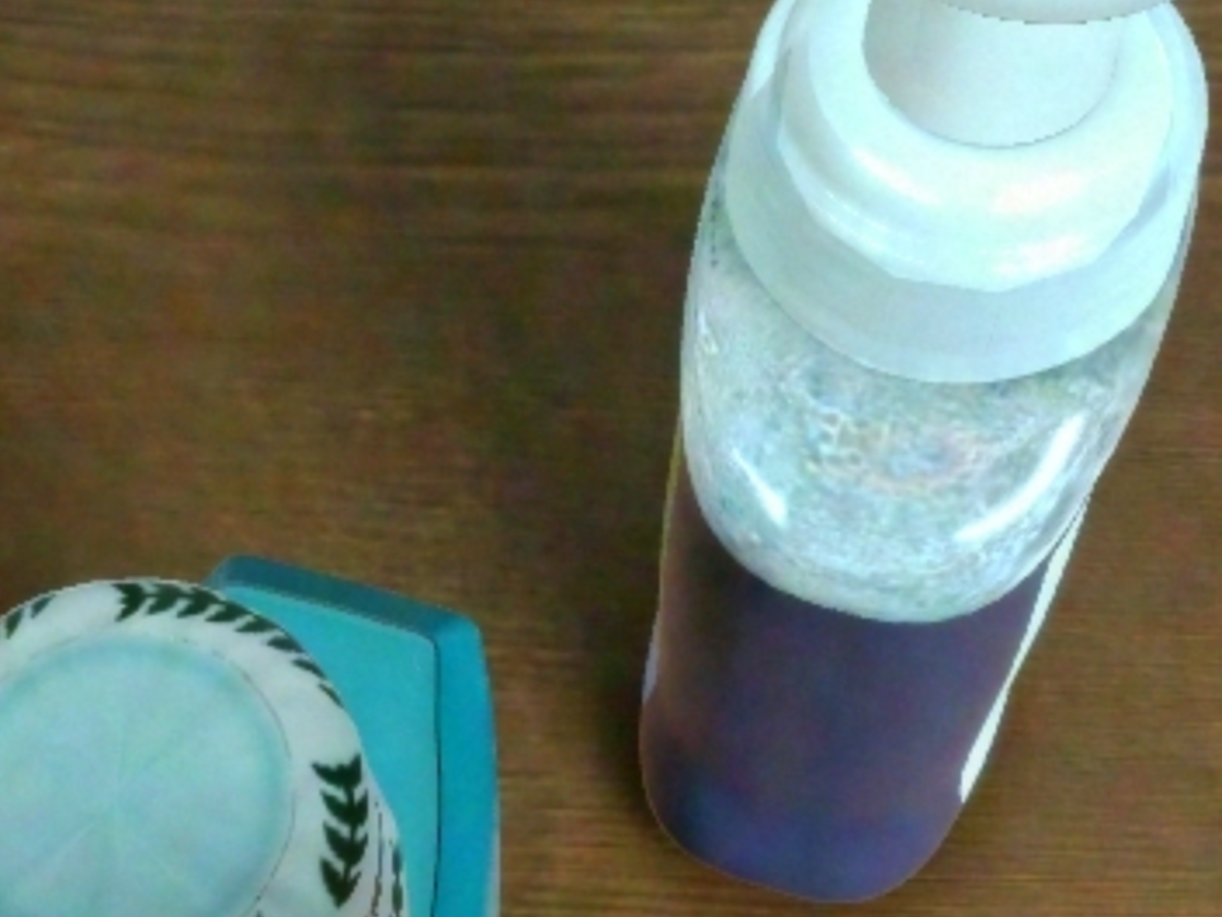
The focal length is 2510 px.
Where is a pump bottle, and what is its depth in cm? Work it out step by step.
Pixel: (803, 474)
Edge pixels: (670, 472), (1068, 552)
Size in pixels = √((1068 − 670)² + (552 − 472)²) = 406 px
Actual size ≈ 4.0 cm
Distance from the camera = focal length × actual size ÷ size in pixels = 2510 × 4.0 ÷ 406 = 24.7 cm
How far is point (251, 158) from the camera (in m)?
0.385
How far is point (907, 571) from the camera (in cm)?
23.8
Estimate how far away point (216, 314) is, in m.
0.373
